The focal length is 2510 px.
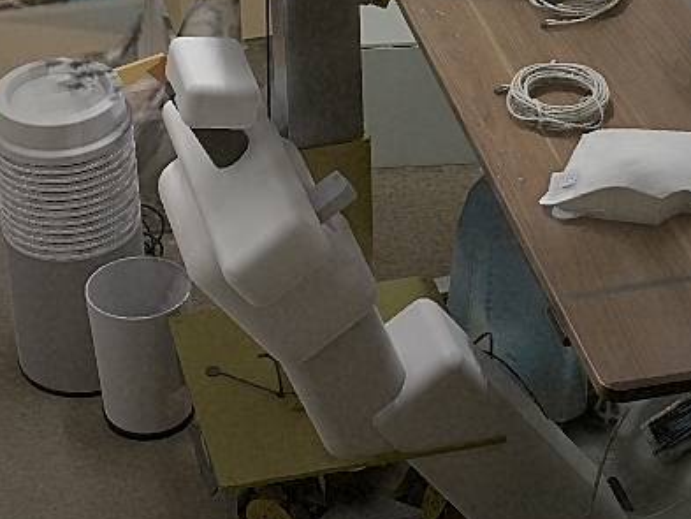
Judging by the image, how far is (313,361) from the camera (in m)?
4.116

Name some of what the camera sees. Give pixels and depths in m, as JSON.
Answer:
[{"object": "light grey ribbed cylinder", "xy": [57, 190], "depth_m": 4.598}, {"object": "white coiled cable", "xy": [591, 113], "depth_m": 3.985}]

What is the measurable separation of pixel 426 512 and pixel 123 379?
64.2cm

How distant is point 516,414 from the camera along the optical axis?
4.294m

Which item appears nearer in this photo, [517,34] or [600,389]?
[600,389]

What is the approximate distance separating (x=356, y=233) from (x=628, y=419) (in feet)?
2.538

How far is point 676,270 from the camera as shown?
12.036ft

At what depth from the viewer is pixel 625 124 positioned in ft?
13.116

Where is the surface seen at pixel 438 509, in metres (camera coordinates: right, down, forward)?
(0.165, 0.443, 4.479)

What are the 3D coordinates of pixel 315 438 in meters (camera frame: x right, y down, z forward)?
(-0.051, 0.307, 4.300)

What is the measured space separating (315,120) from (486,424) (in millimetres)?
615

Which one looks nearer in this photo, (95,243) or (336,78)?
(336,78)

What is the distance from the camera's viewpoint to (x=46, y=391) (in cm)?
488.7

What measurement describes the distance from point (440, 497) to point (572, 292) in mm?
928

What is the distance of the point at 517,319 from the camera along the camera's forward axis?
4676 millimetres

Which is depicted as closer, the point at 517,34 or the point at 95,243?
the point at 517,34

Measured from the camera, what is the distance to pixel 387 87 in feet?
17.716

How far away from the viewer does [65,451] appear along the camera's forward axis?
186.73 inches
